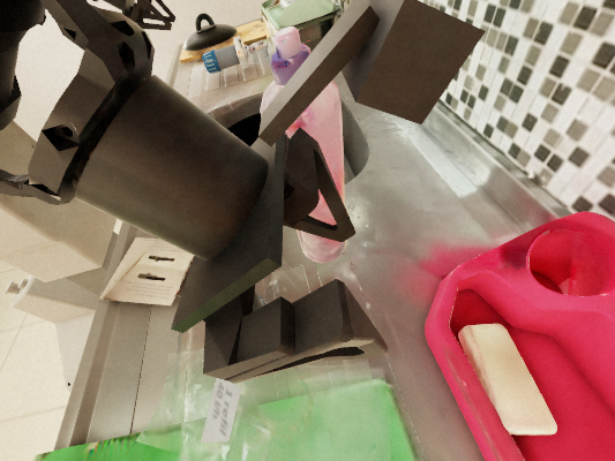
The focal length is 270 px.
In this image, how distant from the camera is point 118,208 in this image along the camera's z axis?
90 millimetres

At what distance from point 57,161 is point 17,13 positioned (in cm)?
4.2

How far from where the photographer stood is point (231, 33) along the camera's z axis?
89.2 centimetres

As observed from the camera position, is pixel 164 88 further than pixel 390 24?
Yes

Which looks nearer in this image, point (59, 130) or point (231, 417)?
point (59, 130)

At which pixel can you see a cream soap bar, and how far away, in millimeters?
(509, 386), 215 millimeters

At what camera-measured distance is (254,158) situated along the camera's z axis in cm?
11.2

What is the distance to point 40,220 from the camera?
0.48m

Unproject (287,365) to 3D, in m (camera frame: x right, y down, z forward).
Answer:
(-0.010, 0.062, 0.121)

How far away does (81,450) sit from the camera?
9.54 inches

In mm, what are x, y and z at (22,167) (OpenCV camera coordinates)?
(-553, -121, 470)

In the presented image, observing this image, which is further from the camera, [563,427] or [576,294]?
[576,294]

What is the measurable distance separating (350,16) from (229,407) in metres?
0.26

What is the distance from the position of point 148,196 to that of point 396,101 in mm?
84

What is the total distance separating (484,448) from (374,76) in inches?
10.84

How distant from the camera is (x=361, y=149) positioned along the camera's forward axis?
1.694 feet

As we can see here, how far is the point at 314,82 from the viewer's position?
83mm

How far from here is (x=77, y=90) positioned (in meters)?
0.07
